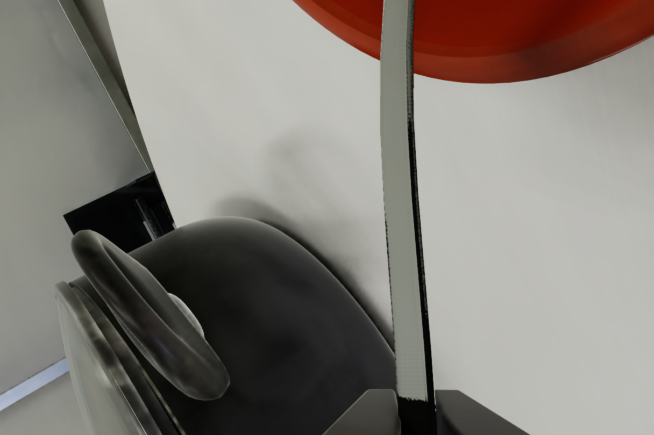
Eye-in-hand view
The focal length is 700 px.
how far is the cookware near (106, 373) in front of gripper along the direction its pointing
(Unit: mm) 170 mm.
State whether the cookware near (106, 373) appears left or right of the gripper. Left.
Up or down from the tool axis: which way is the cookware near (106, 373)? Down.
